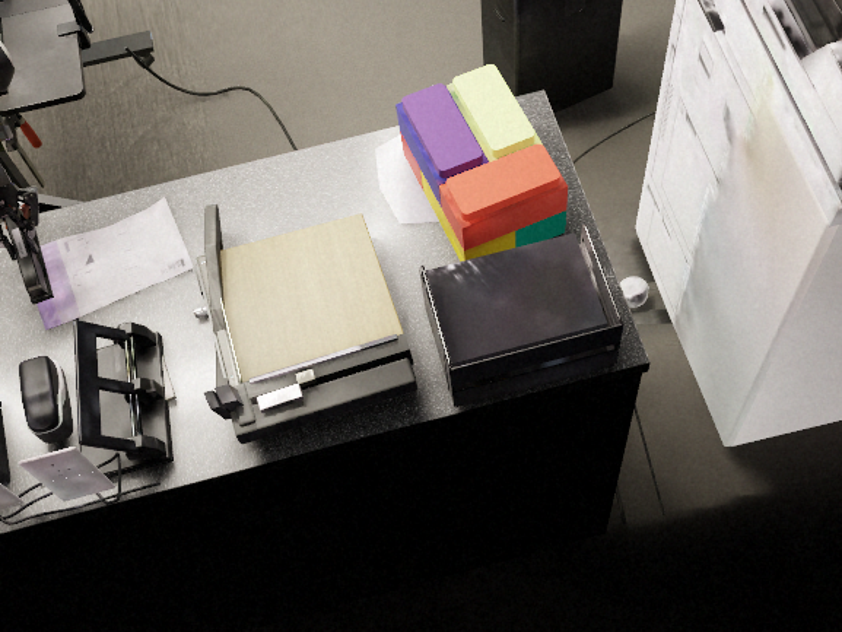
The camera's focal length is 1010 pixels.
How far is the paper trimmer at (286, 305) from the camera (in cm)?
168.3
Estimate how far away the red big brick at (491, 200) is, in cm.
165.9
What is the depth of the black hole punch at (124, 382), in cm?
170.4
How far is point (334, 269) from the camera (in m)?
1.716
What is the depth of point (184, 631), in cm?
230.1
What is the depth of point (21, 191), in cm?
164.5
